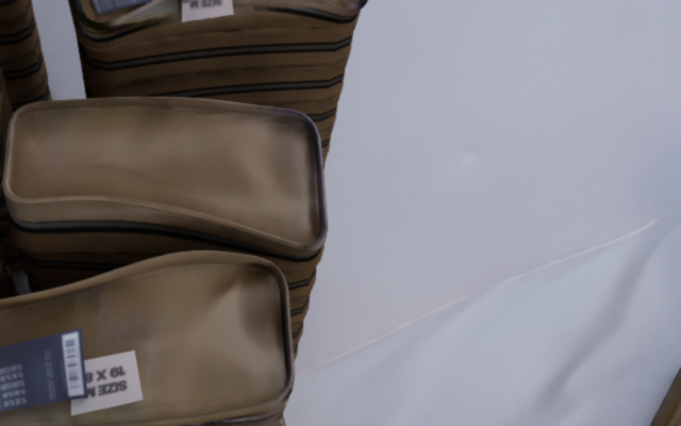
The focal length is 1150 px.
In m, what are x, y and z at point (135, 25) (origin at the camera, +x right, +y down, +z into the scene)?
(-0.126, -0.116, 0.711)

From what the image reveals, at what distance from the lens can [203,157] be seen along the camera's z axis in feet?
2.12

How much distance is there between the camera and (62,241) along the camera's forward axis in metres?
0.65

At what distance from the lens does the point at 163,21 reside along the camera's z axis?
0.72 meters

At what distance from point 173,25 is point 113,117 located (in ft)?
0.31

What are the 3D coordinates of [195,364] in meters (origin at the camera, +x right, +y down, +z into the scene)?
(-0.075, 0.078, 0.593)

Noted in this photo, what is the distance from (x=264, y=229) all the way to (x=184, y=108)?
89mm

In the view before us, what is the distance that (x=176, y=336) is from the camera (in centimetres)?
59.8

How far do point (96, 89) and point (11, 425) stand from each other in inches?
10.63

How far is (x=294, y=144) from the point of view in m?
0.65

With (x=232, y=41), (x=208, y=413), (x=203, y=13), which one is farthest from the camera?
(x=232, y=41)

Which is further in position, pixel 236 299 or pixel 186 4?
pixel 186 4

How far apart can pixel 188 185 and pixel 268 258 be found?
61 millimetres

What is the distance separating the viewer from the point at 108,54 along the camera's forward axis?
72.8 centimetres

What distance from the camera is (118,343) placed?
0.59 meters

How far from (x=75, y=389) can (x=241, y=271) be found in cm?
10.5

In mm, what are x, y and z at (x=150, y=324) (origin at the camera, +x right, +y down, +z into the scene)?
(-99, 58, 599)

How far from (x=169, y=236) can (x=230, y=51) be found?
163mm

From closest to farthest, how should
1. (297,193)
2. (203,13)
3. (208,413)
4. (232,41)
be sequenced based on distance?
(208,413) → (297,193) → (203,13) → (232,41)

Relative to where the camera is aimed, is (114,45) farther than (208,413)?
Yes

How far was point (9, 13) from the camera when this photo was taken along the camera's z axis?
0.82m

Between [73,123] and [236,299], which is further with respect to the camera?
[73,123]

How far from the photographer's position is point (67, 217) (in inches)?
24.85
